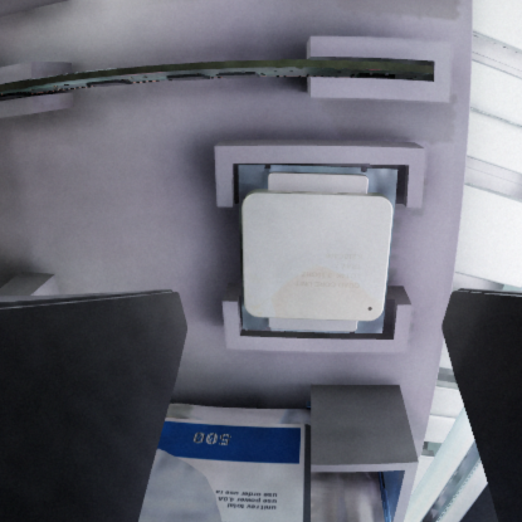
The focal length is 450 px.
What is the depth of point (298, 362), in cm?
15.9
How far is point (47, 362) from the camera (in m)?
0.041
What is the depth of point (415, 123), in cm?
13.0
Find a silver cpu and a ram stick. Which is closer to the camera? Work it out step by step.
Silver cpu: pixel (326, 269), depth: about 13.0 cm
Ram stick: pixel (326, 66), depth: about 9.8 cm
Compare the depths: 9.8 < 13.0
Closer: ram stick
